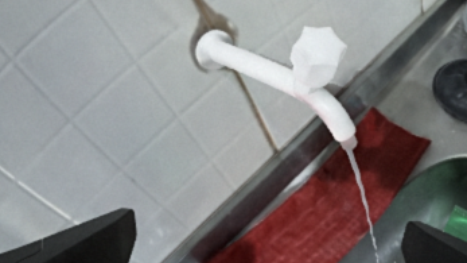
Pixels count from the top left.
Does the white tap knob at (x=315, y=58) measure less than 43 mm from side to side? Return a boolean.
True

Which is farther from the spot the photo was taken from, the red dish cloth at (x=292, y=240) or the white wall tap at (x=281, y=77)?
red dish cloth

